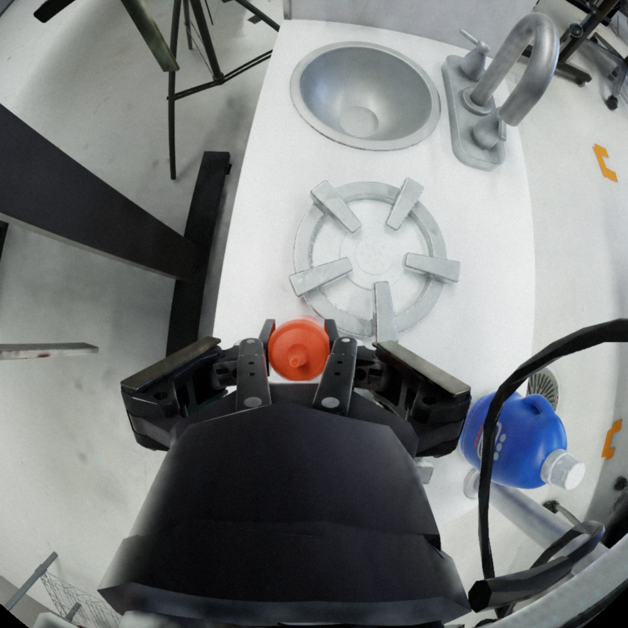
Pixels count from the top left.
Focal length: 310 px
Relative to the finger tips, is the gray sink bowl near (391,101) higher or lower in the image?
higher
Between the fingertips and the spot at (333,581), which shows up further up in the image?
the fingertips
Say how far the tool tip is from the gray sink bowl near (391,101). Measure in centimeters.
31.0 cm
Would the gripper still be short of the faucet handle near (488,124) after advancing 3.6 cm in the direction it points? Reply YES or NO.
YES
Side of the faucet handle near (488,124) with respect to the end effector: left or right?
right
